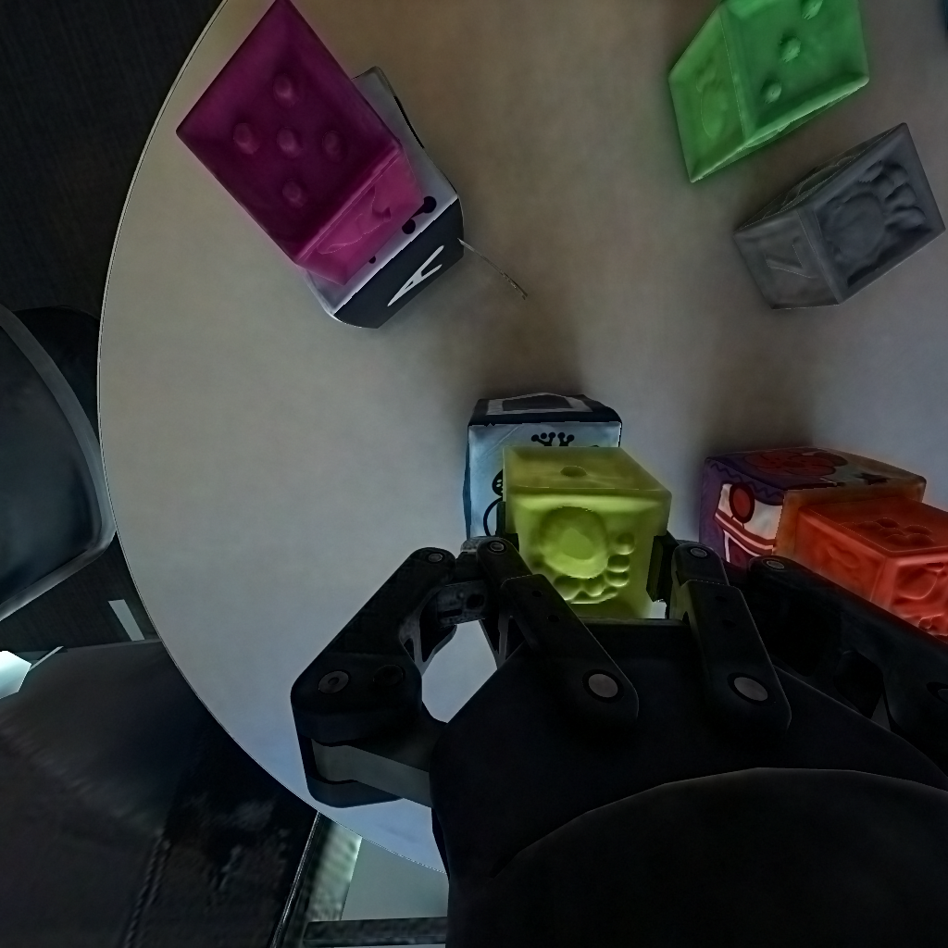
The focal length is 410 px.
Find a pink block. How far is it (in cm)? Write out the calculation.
Pixel: (307, 134)
Opposite edges: (240, 206), (362, 94)
Apparent size = sqrt((362 - 240)^2 + (206 - 94)^2) = 166 px
True size: about 5.4 cm
Distance from the camera = focal length * true size / apparent size = 410 * 5.4 / 166 = 13.3 cm
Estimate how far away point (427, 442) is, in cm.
30.0
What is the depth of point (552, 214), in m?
0.250
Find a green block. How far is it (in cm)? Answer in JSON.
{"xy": [779, 83], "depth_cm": 18.1}
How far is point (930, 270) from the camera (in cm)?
25.1
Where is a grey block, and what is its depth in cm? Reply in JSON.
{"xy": [850, 242], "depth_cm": 20.1}
